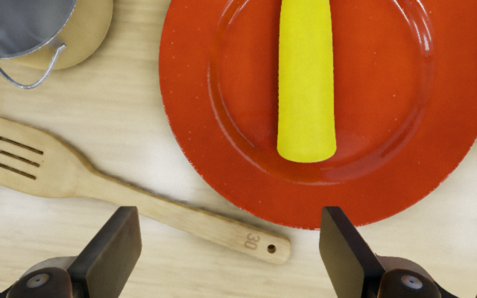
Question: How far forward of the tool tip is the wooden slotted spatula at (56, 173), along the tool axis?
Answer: roughly 0.126 m

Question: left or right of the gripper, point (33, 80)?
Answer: left

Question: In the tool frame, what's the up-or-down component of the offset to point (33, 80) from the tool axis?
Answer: 0.050 m up

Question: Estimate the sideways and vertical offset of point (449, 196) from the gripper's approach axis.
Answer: 0.184 m to the right and 0.045 m down

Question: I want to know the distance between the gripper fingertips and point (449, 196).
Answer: roughly 0.222 m

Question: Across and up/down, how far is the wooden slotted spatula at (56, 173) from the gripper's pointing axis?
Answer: 0.158 m to the left and 0.029 m down

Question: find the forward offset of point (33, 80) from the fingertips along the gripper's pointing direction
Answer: roughly 0.154 m

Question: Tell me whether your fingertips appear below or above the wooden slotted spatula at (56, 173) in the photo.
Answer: below

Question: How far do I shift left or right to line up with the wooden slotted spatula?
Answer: 0.158 m to the left

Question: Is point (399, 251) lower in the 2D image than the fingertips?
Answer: yes

